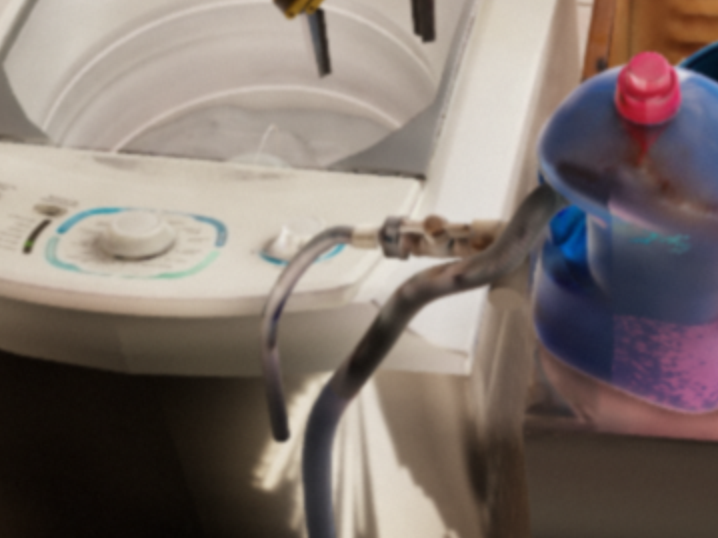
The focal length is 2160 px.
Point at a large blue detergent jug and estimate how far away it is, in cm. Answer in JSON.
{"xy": [653, 253], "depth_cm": 165.5}
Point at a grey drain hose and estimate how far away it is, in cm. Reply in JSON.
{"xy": [313, 475], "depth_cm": 194.4}
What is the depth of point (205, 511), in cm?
209.8
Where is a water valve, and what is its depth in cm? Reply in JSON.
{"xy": [403, 251], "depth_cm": 172.9}
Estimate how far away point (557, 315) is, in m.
1.800
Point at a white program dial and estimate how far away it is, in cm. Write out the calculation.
Pixel: (155, 243)
Edge pixels: (100, 236), (175, 236)
Size in the image = 175 - 100 = 75 px
Actual size: about 6.3 cm
Distance = focal length * actual size / size in the image = 2160 * 6.3 / 75 = 181.4 cm
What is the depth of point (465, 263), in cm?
169.4
